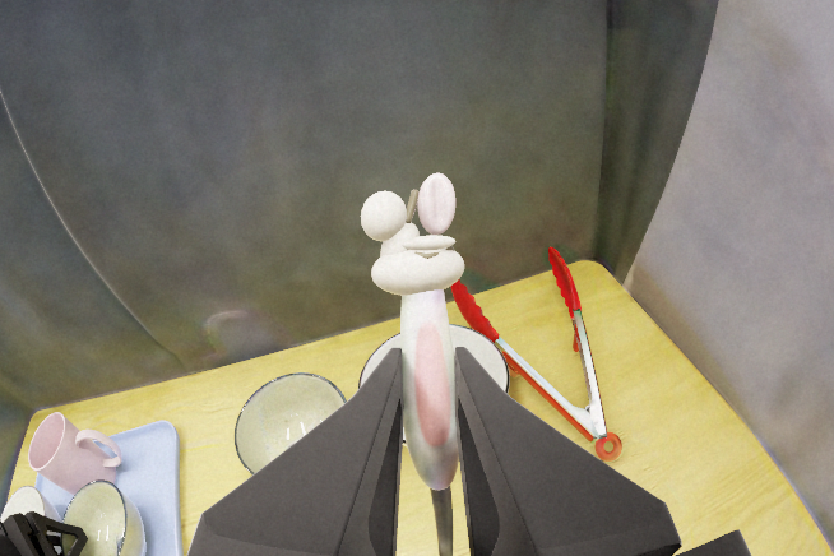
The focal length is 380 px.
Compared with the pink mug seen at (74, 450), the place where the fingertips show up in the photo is higher.
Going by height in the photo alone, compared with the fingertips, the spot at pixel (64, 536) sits lower.
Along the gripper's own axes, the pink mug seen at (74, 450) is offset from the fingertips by 38.9 cm to the left, 21.0 cm down and 4.8 cm forward.
